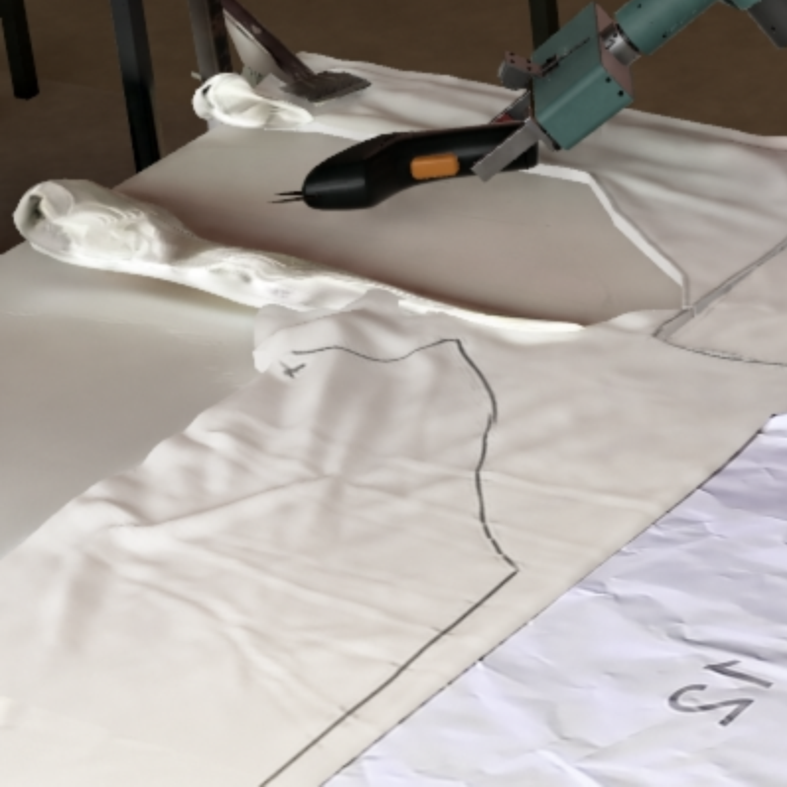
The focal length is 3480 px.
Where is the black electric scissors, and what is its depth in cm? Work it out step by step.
Pixel: (429, 160)
Edge pixels: (387, 134), (404, 189)
Apparent size = sqrt((404 - 387)^2 + (189 - 134)^2) = 58 px
Actual size: about 5.1 cm
Depth = focal length * actual size / apparent size = 3480 * 5.1 / 58 = 306.0 cm
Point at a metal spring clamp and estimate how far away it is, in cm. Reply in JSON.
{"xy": [259, 60], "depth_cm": 330.6}
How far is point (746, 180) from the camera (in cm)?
299.6
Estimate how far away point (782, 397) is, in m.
2.61
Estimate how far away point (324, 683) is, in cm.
230.9
